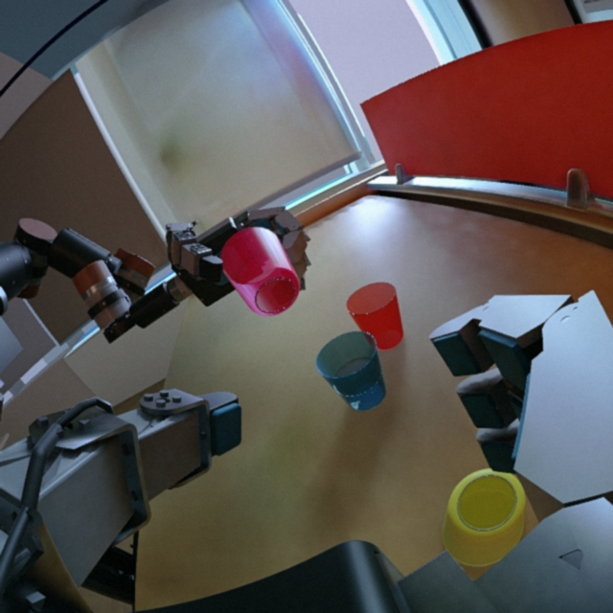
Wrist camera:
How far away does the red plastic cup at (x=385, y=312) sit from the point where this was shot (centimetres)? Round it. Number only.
39
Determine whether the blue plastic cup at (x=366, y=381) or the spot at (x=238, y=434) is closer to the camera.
spot at (x=238, y=434)
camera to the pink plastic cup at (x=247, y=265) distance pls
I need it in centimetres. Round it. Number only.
29
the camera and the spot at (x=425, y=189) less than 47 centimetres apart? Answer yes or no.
no
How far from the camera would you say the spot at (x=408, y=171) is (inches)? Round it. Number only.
37
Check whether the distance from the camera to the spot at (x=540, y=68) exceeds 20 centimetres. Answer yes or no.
yes
